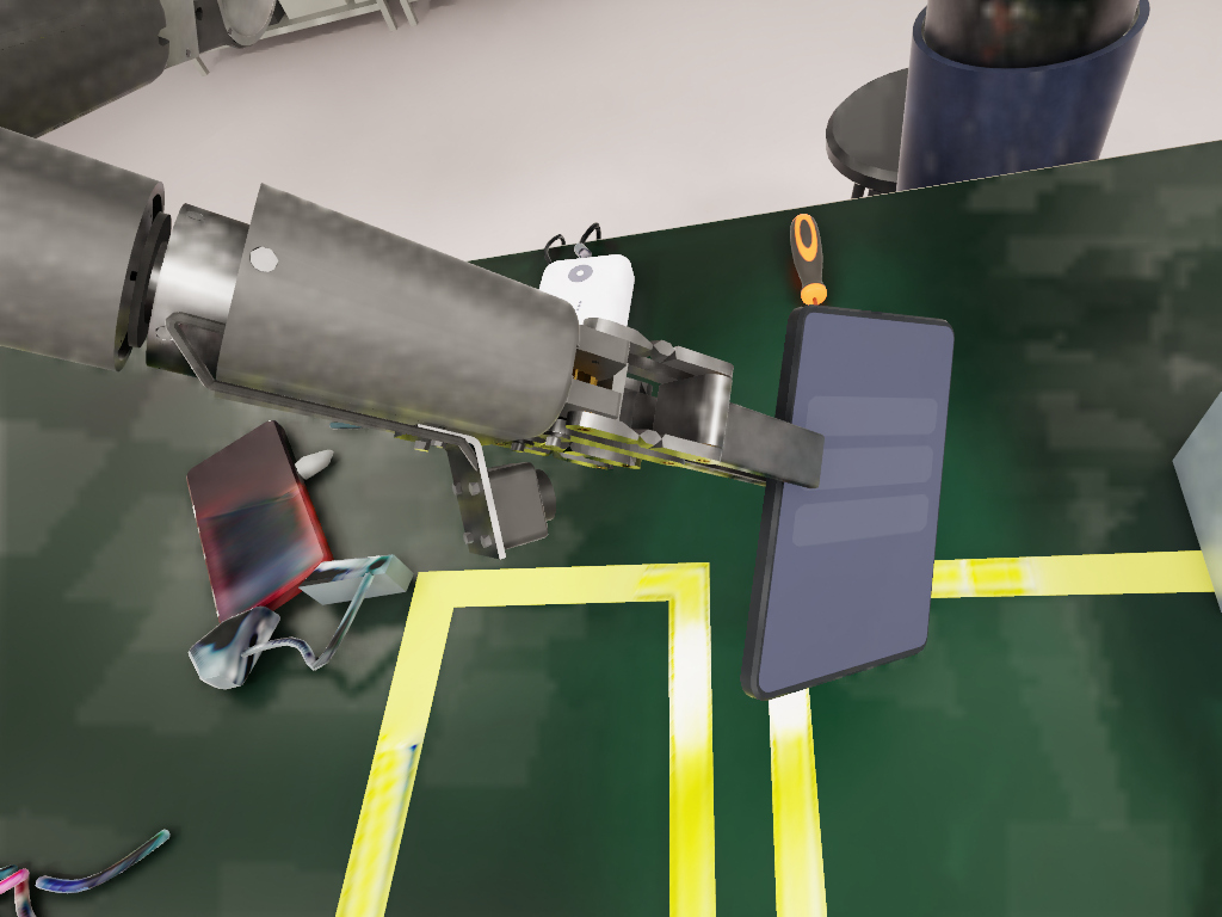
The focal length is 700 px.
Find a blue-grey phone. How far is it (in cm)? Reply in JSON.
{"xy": [882, 504], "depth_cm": 30.1}
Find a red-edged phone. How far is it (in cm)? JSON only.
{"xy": [255, 475], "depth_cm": 53.7}
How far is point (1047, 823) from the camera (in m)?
0.309
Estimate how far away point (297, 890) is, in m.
0.368
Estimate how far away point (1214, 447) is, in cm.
34.6
